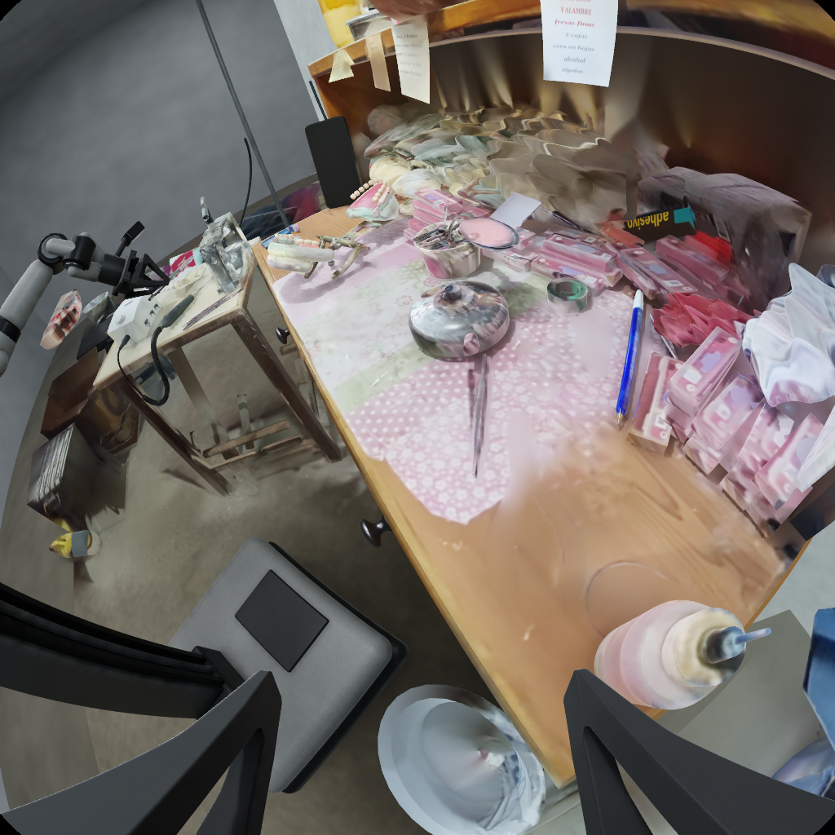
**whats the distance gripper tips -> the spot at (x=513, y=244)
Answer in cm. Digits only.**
29.7

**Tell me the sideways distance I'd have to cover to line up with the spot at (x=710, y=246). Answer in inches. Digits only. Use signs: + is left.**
-10.6

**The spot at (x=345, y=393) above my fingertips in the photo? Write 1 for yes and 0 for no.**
1

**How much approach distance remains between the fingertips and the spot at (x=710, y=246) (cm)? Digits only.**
24.3

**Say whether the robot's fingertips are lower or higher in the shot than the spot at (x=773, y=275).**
lower

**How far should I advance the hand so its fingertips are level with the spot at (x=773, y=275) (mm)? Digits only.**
181

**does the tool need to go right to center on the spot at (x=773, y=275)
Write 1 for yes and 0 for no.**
1

